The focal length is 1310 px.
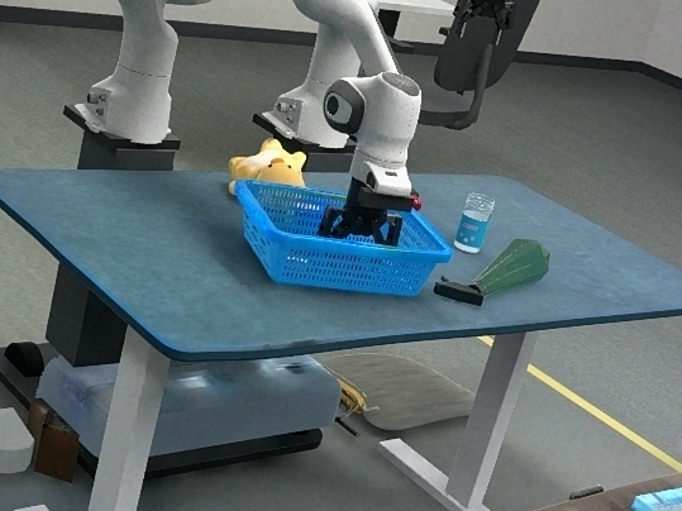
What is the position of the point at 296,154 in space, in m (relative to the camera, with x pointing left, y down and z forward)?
(0.086, -0.196, 2.555)

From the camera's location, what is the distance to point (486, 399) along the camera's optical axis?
118.68 inches

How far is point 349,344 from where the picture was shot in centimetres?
207.5

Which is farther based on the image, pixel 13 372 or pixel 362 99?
pixel 13 372

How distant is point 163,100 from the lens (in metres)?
2.694

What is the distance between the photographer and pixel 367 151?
2178 millimetres

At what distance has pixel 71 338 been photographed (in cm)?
282.0

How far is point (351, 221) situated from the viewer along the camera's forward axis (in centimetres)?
223.7

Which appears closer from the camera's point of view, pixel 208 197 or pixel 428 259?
pixel 428 259

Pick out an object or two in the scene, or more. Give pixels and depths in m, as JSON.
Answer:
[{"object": "clear plastic jar", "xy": [477, 216], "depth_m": 2.573}, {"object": "blue basket", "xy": [397, 275], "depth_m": 2.246}]

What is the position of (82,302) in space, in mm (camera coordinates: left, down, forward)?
(548, 101, 2777)

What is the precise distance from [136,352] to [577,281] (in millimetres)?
899

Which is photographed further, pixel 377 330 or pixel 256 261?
pixel 256 261

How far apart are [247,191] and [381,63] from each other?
1.071 ft

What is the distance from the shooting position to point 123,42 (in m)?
2.646

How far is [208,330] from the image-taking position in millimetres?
1955

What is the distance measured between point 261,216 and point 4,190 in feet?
1.547

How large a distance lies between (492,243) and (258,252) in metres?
0.636
